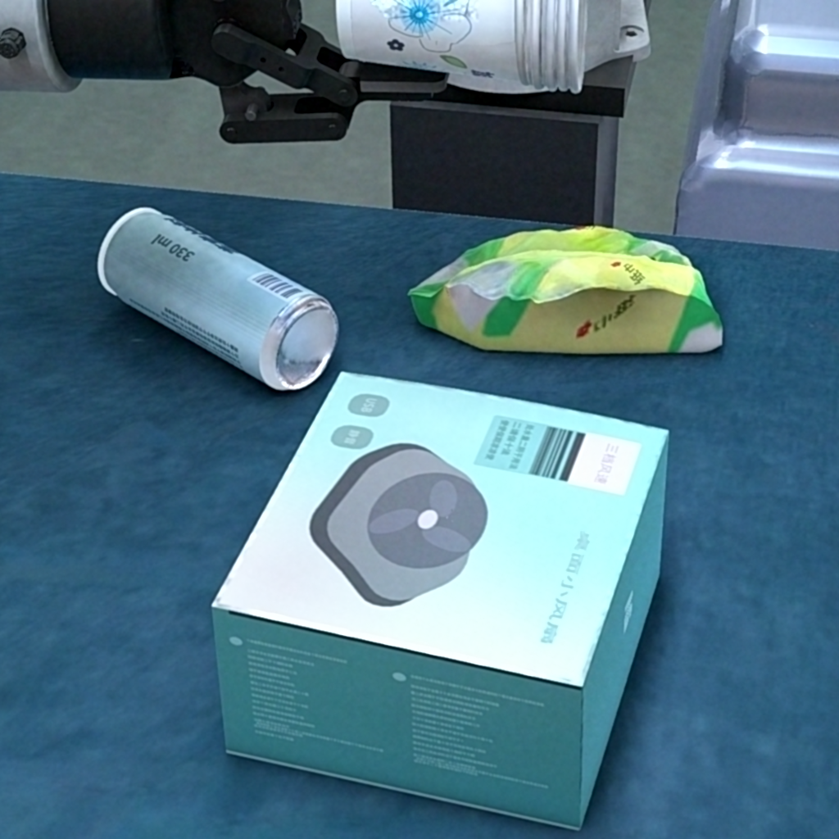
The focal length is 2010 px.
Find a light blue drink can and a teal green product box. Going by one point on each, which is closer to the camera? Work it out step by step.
Light blue drink can: at (170, 270), depth ≈ 110.3 cm
Teal green product box: at (478, 572), depth ≈ 84.8 cm
Depths: 84.8 < 110.3
Closer: teal green product box
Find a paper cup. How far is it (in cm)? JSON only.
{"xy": [373, 34], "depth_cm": 85.7}
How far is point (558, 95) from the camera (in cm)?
132.1
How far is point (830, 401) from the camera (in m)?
1.083
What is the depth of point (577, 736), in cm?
81.7
